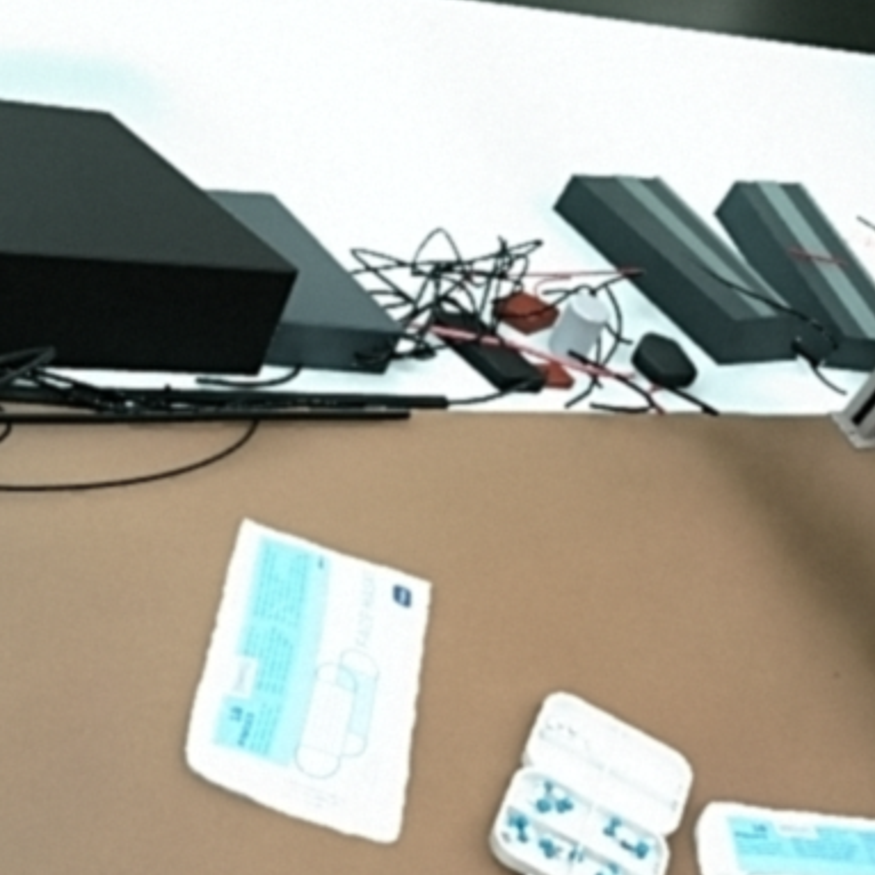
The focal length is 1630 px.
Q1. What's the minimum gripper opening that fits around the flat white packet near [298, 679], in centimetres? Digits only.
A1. 14.7

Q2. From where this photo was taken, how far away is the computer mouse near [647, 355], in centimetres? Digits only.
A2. 151.2

